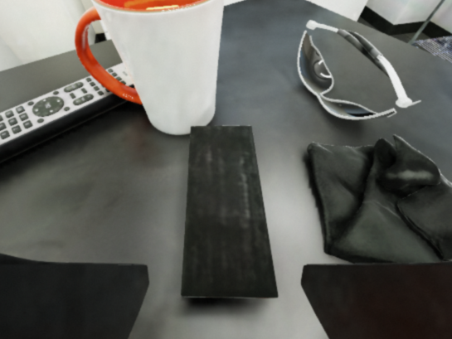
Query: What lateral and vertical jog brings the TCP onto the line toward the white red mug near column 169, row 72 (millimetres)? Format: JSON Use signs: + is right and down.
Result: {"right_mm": -37, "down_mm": -100}
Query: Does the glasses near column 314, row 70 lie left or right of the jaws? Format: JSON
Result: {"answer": "right"}
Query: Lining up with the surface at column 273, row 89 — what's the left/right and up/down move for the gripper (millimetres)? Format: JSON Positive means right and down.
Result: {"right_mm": 68, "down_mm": -97}
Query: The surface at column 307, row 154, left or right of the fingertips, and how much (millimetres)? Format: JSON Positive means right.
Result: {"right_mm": 84}
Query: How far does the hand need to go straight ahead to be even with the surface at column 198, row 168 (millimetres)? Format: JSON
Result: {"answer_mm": 69}
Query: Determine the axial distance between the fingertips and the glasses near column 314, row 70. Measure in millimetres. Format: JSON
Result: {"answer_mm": 205}
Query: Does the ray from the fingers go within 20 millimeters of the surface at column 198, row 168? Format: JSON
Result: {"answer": false}
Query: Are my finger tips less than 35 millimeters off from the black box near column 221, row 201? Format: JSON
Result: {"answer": false}
